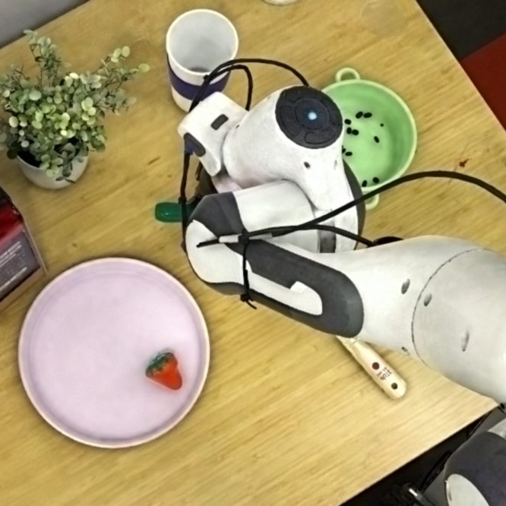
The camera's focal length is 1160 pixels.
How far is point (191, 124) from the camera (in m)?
1.245
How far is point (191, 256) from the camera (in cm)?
114.2
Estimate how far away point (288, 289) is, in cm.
103.1
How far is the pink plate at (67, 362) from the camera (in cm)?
150.0
